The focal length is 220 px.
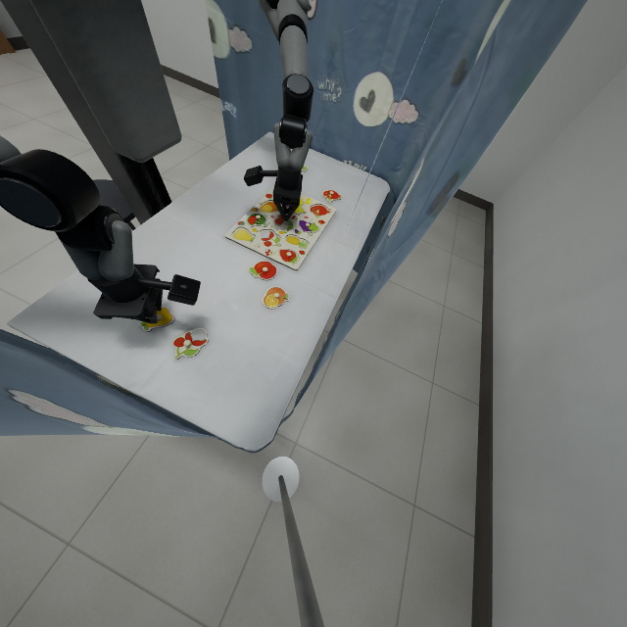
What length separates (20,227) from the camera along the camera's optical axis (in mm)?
1336

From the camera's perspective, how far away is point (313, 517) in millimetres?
926

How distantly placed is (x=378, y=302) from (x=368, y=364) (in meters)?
0.457

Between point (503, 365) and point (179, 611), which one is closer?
point (179, 611)

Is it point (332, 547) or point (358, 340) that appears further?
point (358, 340)

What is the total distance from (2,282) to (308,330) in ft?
5.792

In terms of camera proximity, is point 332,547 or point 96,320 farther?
point 332,547

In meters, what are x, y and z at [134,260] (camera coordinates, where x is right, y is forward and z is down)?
(-0.423, 0.524, -0.126)

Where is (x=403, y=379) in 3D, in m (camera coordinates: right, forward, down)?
(0.517, 1.280, 0.382)

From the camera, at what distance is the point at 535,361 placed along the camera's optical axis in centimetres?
109.4

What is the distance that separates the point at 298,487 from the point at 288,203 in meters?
1.113

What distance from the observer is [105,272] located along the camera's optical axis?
0.305m

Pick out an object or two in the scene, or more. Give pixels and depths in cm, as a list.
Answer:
- fruit puzzle board (275,237): 62.9 cm

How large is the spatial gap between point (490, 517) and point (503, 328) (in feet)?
3.249

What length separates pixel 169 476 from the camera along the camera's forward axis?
912 mm

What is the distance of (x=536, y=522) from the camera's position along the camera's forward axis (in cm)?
81.7

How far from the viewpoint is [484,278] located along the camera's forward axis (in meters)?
1.789

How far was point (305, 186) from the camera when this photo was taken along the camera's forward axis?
2.525 feet
